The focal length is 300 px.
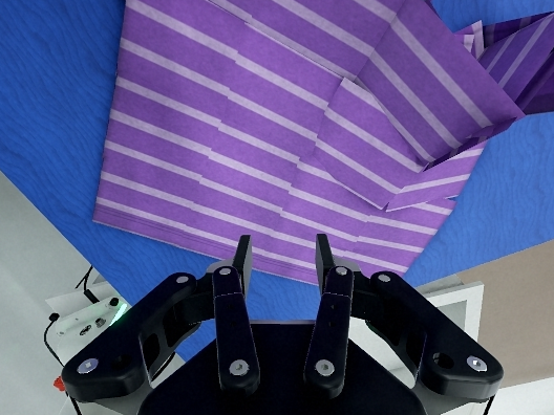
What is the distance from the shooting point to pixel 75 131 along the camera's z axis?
0.829 ft

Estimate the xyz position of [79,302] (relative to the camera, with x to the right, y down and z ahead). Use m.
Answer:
(-0.408, 0.197, 0.630)

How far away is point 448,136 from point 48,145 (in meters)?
0.309

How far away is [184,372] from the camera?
0.309ft

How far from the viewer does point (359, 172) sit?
26.3 cm

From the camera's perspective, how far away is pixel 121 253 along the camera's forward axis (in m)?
0.310

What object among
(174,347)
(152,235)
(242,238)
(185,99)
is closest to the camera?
(174,347)

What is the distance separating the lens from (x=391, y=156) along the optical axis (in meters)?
0.245

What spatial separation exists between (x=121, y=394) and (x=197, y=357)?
2.4cm

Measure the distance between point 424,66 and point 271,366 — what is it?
184 mm

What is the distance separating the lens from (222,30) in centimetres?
21.6

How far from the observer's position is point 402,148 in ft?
0.783

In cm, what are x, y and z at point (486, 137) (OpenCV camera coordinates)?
(12.4, -4.1, 17.7)

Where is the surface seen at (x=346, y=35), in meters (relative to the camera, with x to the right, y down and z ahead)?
(0.045, -0.110, 0.196)

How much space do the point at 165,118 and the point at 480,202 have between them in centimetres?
31.4

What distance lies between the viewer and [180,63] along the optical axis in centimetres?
22.7

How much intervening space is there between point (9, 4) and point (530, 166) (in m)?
0.447

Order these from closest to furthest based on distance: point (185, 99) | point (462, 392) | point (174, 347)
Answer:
point (462, 392) < point (174, 347) < point (185, 99)

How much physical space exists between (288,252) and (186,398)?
0.767 ft

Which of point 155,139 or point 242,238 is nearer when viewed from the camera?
point 242,238

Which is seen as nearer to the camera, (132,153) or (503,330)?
(132,153)

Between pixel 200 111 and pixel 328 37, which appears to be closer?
pixel 328 37

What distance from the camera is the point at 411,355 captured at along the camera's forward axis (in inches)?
4.60
